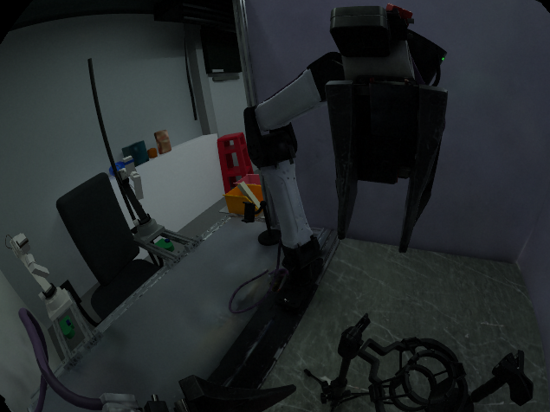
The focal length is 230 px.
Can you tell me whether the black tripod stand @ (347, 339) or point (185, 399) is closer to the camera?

point (185, 399)

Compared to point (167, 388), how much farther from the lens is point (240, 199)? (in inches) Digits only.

26.7

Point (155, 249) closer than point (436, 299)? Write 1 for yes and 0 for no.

0

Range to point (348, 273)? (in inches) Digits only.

25.2

